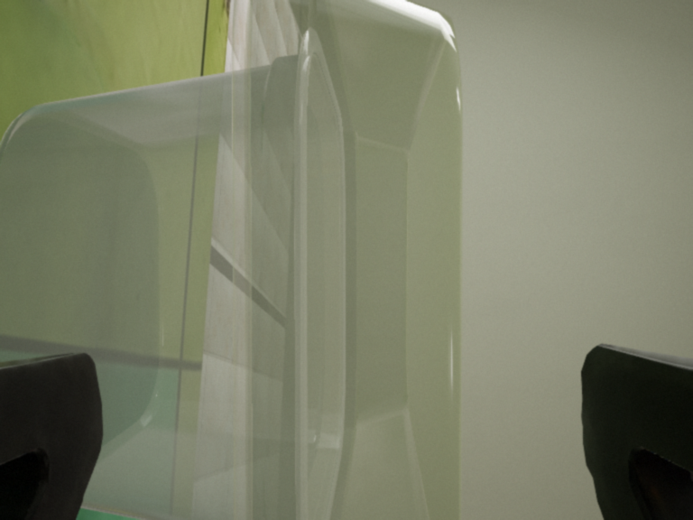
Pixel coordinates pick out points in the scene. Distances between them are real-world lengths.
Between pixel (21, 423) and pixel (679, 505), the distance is 7.0 cm.
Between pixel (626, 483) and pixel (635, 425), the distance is 0.7 cm.
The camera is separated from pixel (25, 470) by 6.3 cm.
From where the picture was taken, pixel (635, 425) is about 6.2 cm away.
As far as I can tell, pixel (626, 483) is 6.4 cm from the camera.
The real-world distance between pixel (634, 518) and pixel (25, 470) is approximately 6.8 cm.
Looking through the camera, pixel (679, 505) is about 6.1 cm away.
